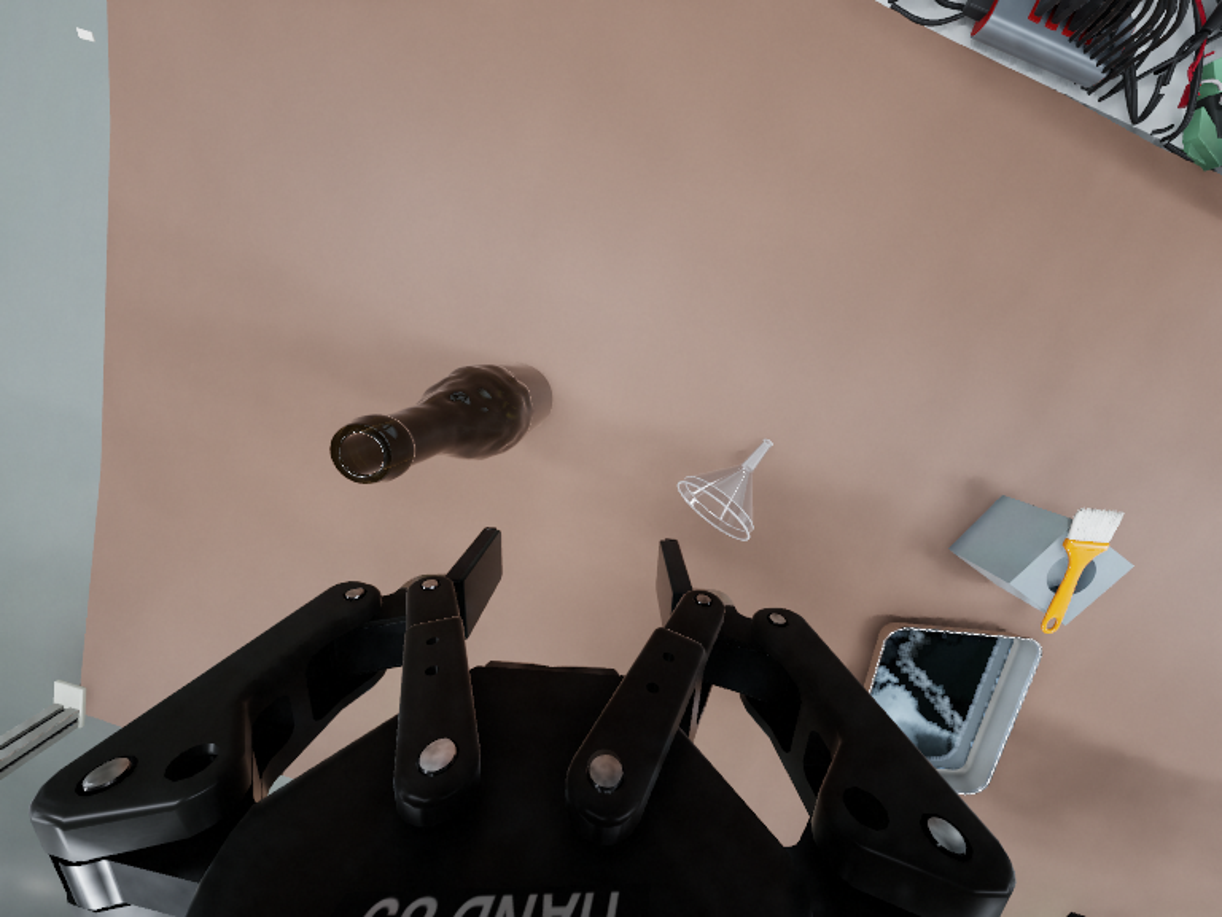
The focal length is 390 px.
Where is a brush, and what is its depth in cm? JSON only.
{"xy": [1101, 527], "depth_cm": 39.6}
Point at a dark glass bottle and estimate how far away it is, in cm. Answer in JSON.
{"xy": [446, 427], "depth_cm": 22.7}
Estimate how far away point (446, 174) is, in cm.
40.8
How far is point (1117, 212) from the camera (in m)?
0.403
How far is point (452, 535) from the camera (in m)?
0.508
